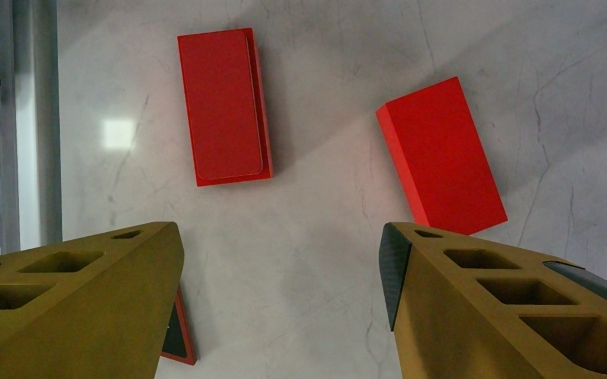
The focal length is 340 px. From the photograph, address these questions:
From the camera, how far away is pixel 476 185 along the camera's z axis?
0.139m

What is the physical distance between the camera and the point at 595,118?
0.162 metres

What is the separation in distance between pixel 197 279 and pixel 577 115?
20.1 cm

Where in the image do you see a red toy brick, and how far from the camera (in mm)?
(453, 189), 139 mm

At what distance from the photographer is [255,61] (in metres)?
0.141

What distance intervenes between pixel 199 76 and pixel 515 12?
0.150 m

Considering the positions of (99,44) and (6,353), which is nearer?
(6,353)

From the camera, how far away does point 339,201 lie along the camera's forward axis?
163 mm

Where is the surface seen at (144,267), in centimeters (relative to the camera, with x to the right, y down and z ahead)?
(-3.3, 1.6, 7.1)

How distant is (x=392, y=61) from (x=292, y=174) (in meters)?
0.072

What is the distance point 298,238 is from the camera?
0.537 feet

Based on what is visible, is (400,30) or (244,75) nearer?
(244,75)

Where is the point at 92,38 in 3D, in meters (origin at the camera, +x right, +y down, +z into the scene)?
(-0.100, -0.071, 0.159)

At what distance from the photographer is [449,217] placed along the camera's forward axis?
0.139 meters

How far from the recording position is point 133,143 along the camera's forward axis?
0.161 meters

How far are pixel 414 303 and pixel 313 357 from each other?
11.7 centimetres

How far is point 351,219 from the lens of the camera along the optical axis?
163 millimetres

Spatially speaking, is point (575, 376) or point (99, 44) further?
point (99, 44)
